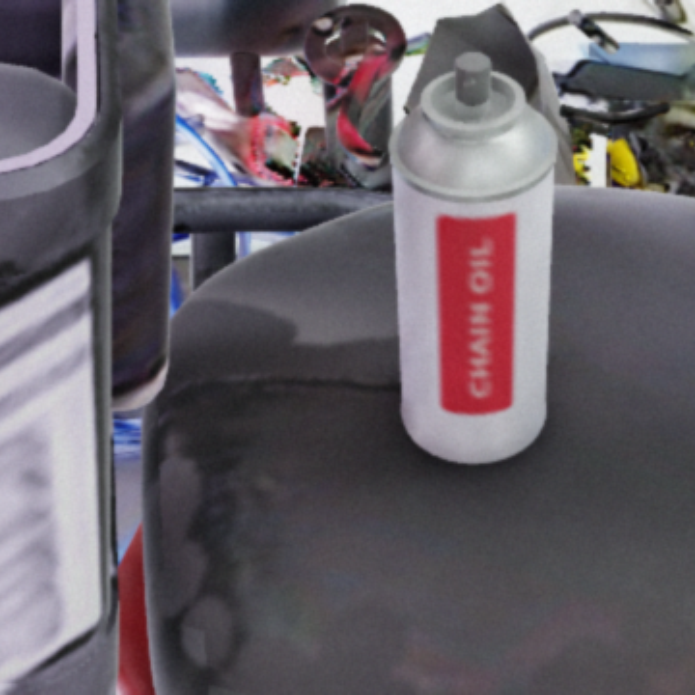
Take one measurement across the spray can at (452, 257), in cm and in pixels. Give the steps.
Physical span ≈ 5.0 cm
Edge pixels: (395, 257), (549, 257)
Span in the image = 549 − 395 = 154 px
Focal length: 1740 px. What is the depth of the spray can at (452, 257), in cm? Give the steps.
Distance from the camera = focal length × physical span ÷ span in the image = 1740 × 5.0 ÷ 154 = 56.5 cm
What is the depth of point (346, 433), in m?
0.625
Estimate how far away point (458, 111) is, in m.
0.532
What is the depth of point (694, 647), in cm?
56.5
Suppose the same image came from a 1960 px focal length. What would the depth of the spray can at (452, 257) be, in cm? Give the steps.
Distance from the camera = focal length × physical span ÷ span in the image = 1960 × 5.0 ÷ 154 = 63.6 cm
